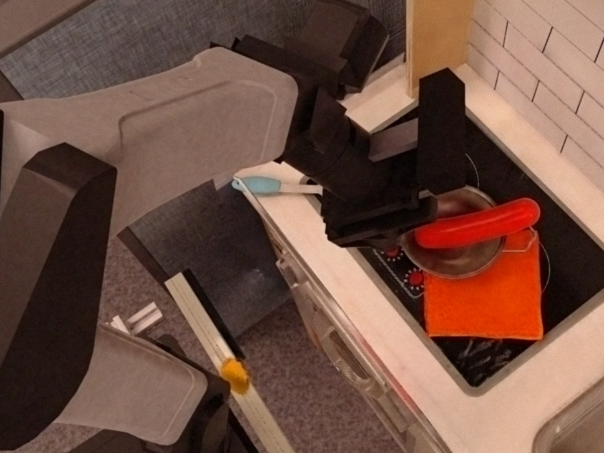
Is the spoon at x=262, y=187 or the point at x=251, y=321 the nearer one? Reply in plain English.
Answer: Between the spoon at x=262, y=187 and the point at x=251, y=321, the one closer to the camera is the spoon at x=262, y=187.
Is it the case that the point at x=450, y=182 lies farther from the camera than the red toy sausage at x=521, y=219? True or false?
Answer: false
Could you estimate how far the point at x=126, y=288 is from the camera? Reply in plain English.
Answer: Seen from the camera, the point at x=126, y=288 lies at a depth of 57.1 in.
How far does the camera sit from the point at x=149, y=145? Reply in plain English.
Answer: The distance between the lens and the point at x=149, y=145 is 13.2 in.
From where this photo was taken, how far away is the point at x=396, y=93? Reply in plain English.
Answer: From the look of it, the point at x=396, y=93 is 31.6 in from the camera.
